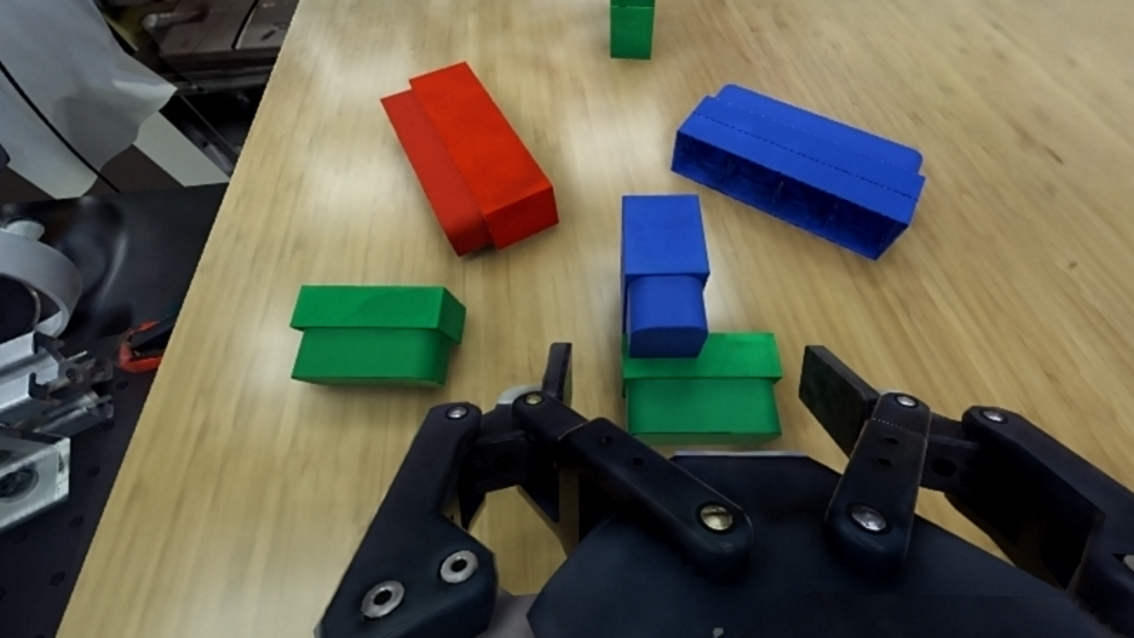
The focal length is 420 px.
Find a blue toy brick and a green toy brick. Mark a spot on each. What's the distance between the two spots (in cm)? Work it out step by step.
Blue toy brick: at (655, 253), depth ≈ 15.8 cm
Green toy brick: at (716, 384), depth ≈ 16.6 cm
Offset across the image ≈ 5.7 cm
Depth offset = 16.6 − 15.8 = 0.8 cm
Distance = √(offset across the image² + depth offset²) = √(5.7² + 0.8²) = 5.8 cm
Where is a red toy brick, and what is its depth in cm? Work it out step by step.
Position in the image: (502, 177)
Edge pixels: (420, 182), (517, 135)
Size in the image = √((517 − 420)² + (182 − 135)²) = 108 px
True size ≈ 5.8 cm
Depth = focal length × true size / size in the image = 420 × 5.8 / 108 = 22.6 cm
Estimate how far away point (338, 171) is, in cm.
26.7
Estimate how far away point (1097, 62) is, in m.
0.32
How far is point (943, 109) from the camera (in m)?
0.30
